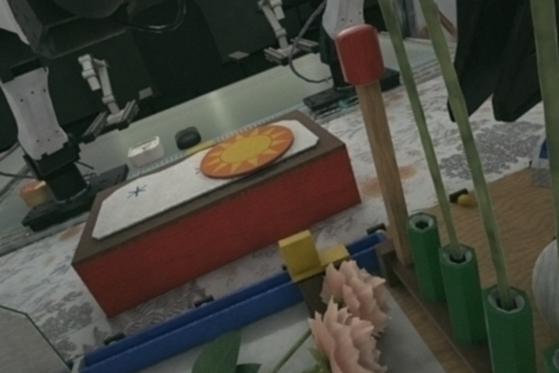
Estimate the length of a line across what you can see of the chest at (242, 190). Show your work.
Real size ~ 33.0 cm
Edges: (74, 269), (345, 143)
Size in pixels = sqrt((345 - 74)**2 + (269 - 143)**2) = 299 px
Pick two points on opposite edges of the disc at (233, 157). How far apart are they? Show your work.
Real size ~ 12.7 cm
Edges: (201, 170), (292, 134)
Size in pixels = sqrt((292 - 201)**2 + (170 - 134)**2) = 98 px
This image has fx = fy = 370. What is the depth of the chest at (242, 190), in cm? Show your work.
Depth = focal length * real size / size in pixels = 370 * 33.0 / 299 = 40.8 cm
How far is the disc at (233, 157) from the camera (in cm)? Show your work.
Depth = focal length * real size / size in pixels = 370 * 12.7 / 98 = 47.9 cm
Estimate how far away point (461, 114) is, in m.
0.152
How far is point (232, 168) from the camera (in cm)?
44.6
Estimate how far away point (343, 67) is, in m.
0.239
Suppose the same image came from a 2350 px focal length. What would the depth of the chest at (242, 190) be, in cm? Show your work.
Depth = focal length * real size / size in pixels = 2350 * 33.0 / 299 = 259.4 cm
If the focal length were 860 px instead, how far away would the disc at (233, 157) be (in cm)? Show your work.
Depth = focal length * real size / size in pixels = 860 * 12.7 / 98 = 111.4 cm
